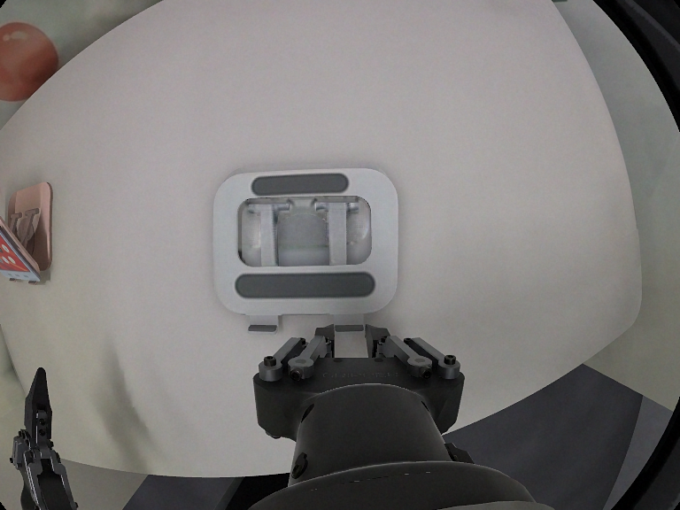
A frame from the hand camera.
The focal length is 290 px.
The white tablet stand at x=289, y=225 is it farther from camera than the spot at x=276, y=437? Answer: yes
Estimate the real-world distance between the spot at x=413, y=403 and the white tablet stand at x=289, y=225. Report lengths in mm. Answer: I'd say 183 millimeters.
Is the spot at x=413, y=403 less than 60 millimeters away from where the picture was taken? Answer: no
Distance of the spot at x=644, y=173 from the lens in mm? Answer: 242 millimeters.
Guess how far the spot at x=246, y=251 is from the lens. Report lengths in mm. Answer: The camera is 238 millimeters from the spot at x=246, y=251.
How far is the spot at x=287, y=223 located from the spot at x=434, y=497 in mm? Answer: ~222 millimeters
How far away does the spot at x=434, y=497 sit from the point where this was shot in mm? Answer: 30 millimeters or so.
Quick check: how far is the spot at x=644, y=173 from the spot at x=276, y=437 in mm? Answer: 532 millimeters or so.
